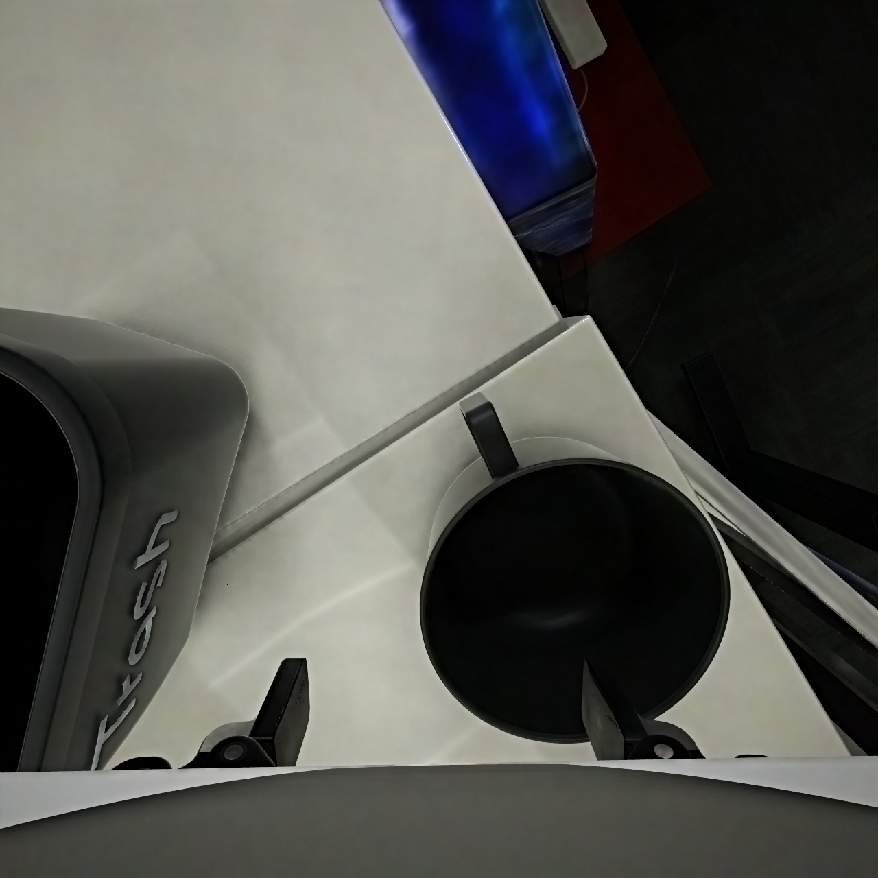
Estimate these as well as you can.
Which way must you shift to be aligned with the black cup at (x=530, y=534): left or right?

Right

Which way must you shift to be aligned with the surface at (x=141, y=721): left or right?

Left

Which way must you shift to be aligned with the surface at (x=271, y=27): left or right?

Left

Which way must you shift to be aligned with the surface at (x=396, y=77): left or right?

Left

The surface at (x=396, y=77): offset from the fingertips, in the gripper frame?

Left: 2.2 cm, up: 23.2 cm, forward: 12.8 cm

